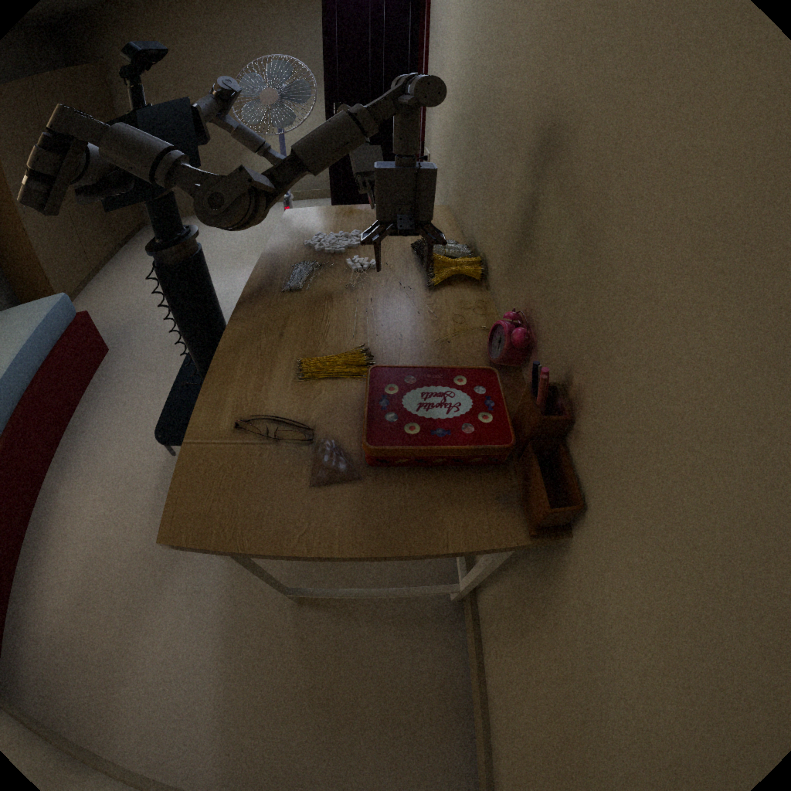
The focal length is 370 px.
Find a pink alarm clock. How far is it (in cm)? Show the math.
Position in the image: (504, 351)
Opposite edges: (509, 311), (509, 365)
Size in the image = 365 - 311 = 54 px
Physical size: about 9.7 cm
Distance = focal length * physical size / size in the image = 370 * 9.7 / 54 = 66.5 cm
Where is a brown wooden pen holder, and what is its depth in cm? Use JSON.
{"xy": [558, 494], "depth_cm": 49.0}
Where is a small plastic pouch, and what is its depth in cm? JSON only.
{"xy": [326, 453], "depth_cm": 53.6}
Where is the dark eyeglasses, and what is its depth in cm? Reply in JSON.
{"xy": [286, 434], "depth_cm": 53.4}
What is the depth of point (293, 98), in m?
1.257
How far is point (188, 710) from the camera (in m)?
0.726
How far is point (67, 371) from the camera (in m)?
1.423
